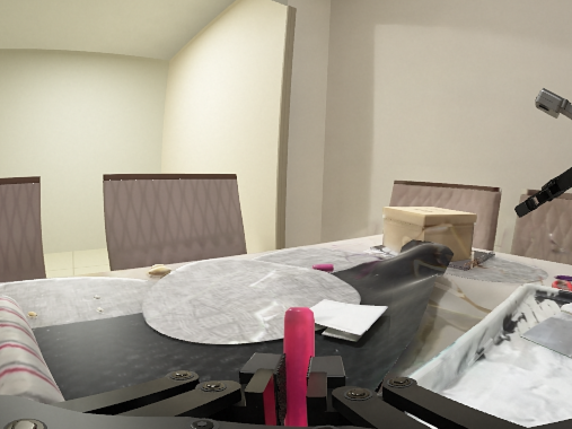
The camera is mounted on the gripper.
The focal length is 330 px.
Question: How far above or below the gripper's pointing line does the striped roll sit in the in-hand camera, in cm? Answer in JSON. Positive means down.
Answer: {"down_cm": 5.3}

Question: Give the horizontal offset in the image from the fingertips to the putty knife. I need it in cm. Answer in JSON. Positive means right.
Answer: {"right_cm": 27.3}

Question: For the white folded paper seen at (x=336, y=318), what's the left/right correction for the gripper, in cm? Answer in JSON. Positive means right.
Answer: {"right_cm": 1.9}

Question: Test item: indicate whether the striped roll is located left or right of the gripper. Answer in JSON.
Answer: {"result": "left"}

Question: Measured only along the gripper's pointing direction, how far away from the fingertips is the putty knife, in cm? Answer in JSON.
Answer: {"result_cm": 19.5}

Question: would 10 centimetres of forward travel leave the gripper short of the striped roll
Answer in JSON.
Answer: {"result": false}

